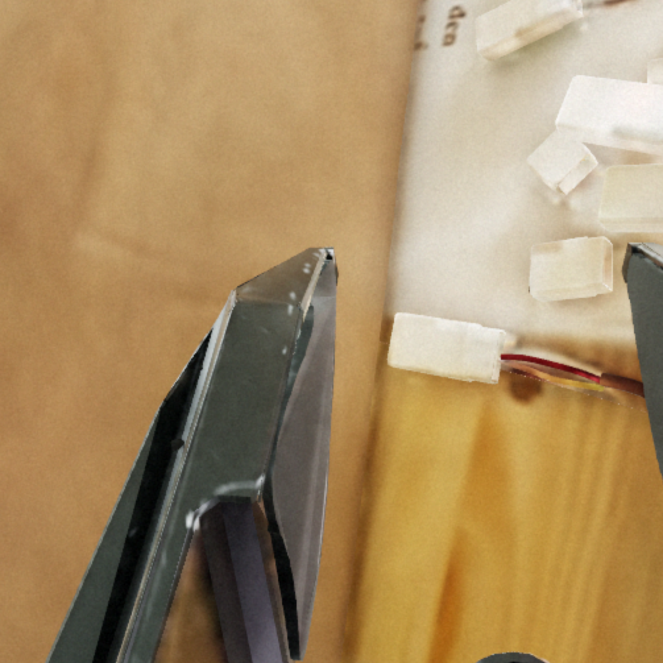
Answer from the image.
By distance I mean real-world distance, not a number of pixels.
1. Any idea how far pixel column 19, row 484 is from pixel column 635, row 100?
144mm.
2. Any idea how far pixel column 214, row 228 is from pixel column 332, row 603?
104mm.
3. Any idea how far pixel column 8, row 419 is from pixel column 340, row 601?
105mm.
4. How far away does pixel column 19, row 484 sit from the point where this was shot?
155mm.
5. Need the farther of pixel column 214, row 228 and pixel column 8, row 419 from the camera.
Pixel column 214, row 228.
6. Estimate the distance from the camera to pixel column 340, row 601.
213mm.
7. Tell me whether pixel column 332, row 603 is closer to the camera than pixel column 286, row 489.
No.
